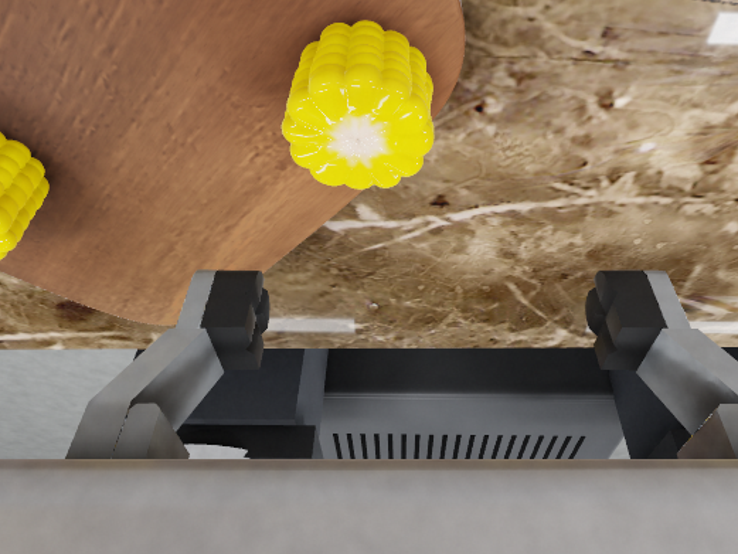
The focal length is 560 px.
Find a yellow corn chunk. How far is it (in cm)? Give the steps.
Position in the image: (376, 114)
Opposite edges: (357, 23), (357, 188)
Apparent span = 188 − 23 = 165 px
Actual span ≈ 5.1 cm
Depth = focal length × actual span / apparent span = 560 × 5.1 / 165 = 17.3 cm
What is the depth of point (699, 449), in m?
0.11
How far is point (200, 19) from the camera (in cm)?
17.5
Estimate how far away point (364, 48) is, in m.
0.16
